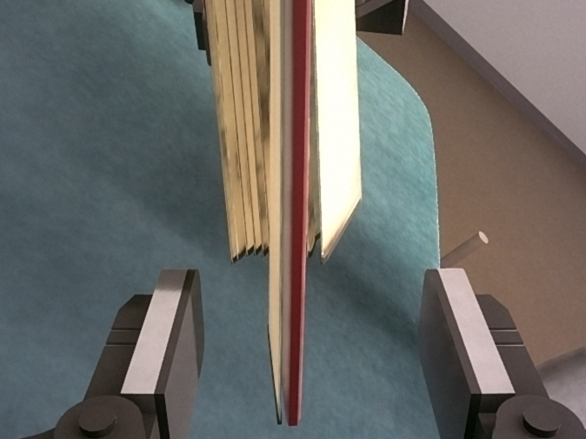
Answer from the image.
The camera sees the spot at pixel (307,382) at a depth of 462 millimeters.
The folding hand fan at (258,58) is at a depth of 155 millimeters.
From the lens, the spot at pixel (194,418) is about 385 millimeters away.
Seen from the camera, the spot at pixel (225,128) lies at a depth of 166 millimeters.
